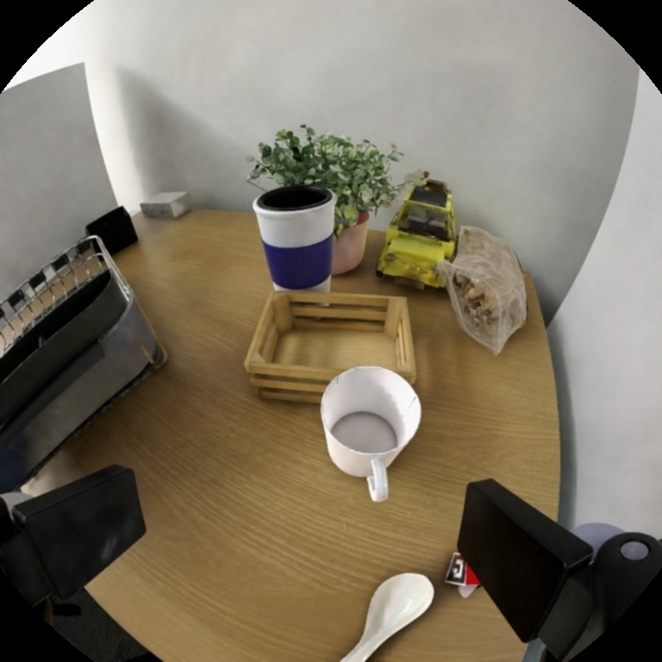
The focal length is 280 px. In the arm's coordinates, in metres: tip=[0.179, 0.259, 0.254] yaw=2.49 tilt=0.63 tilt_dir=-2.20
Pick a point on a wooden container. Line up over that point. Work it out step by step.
Wooden container: pixel (333, 352)
Where the gripper would land: (322, 530)
Gap right in the picture: about 0.010 m
Gap up in the picture: about 0.196 m
Picture right, in the arm's axes = (cos(yaw), sin(yaw)) = (cos(2.49), sin(2.49)) = (-0.795, 0.606)
Picture up, in the arm's axes = (-sin(yaw), cos(yaw)) = (-0.606, -0.795)
Move = gap right * picture right + gap up * picture up = 0.010 * (-0.795, 0.606) + 0.196 * (-0.606, -0.795) = (-0.127, -0.150) m
Goal = tip + move = (0.179, 0.259) + (-0.127, -0.150) = (0.052, 0.109) m
Distance to move = sqrt((-0.127)^2 + (-0.150)^2) = 0.197 m
Lined up before moving (within 0.02 m)? 0.197 >= 0.02, so no
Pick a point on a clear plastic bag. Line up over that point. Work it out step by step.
Clear plastic bag: pixel (480, 298)
Where the gripper would land: (322, 530)
Gap right in the picture: about 0.174 m
Gap up in the picture: about 0.207 m
Picture right, in the arm's axes = (cos(yaw), sin(yaw)) = (cos(2.49), sin(2.49)) = (-0.795, 0.606)
Picture up, in the arm's axes = (-sin(yaw), cos(yaw)) = (-0.606, -0.795)
Move = gap right * picture right + gap up * picture up = 0.174 * (-0.795, 0.606) + 0.207 * (-0.606, -0.795) = (-0.264, -0.059) m
Goal = tip + move = (0.179, 0.259) + (-0.264, -0.059) = (-0.085, 0.200) m
Distance to move = sqrt((-0.264)^2 + (-0.059)^2) = 0.271 m
Lined up before moving (within 0.02 m)? 0.271 >= 0.02, so no
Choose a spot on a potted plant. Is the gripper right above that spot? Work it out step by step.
Potted plant: pixel (351, 209)
Where the gripper would land: (322, 530)
Gap right in the picture: about 0.034 m
Gap up in the picture: about 0.324 m
Picture right, in the arm's axes = (cos(yaw), sin(yaw)) = (cos(2.49), sin(2.49)) = (-0.795, 0.606)
Picture up, in the arm's axes = (-sin(yaw), cos(yaw)) = (-0.606, -0.795)
Move = gap right * picture right + gap up * picture up = 0.034 * (-0.795, 0.606) + 0.324 * (-0.606, -0.795) = (-0.223, -0.237) m
Goal = tip + move = (0.179, 0.259) + (-0.223, -0.237) = (-0.044, 0.022) m
Distance to move = sqrt((-0.223)^2 + (-0.237)^2) = 0.325 m
Lined up (within 0.02 m)? 0.325 >= 0.02, so no
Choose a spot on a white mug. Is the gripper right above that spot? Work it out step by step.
White mug: pixel (354, 444)
Where the gripper would land: (322, 530)
Gap right in the picture: about 0.030 m
Gap up in the picture: about 0.081 m
Picture right, in the arm's axes = (cos(yaw), sin(yaw)) = (cos(2.49), sin(2.49)) = (-0.795, 0.606)
Picture up, in the arm's axes = (-sin(yaw), cos(yaw)) = (-0.606, -0.795)
Move = gap right * picture right + gap up * picture up = 0.030 * (-0.795, 0.606) + 0.081 * (-0.606, -0.795) = (-0.073, -0.046) m
Goal = tip + move = (0.179, 0.259) + (-0.073, -0.046) = (0.106, 0.213) m
Distance to move = sqrt((-0.073)^2 + (-0.046)^2) = 0.086 m
Lined up (within 0.02 m)? 0.086 >= 0.02, so no
